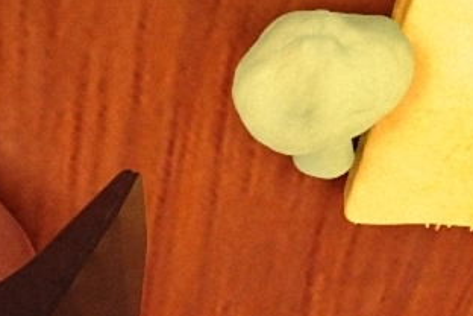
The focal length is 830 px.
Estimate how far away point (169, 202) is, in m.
0.207
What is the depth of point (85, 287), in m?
0.094
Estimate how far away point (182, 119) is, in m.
0.192
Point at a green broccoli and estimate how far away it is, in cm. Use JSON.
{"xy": [332, 82], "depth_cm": 15.6}
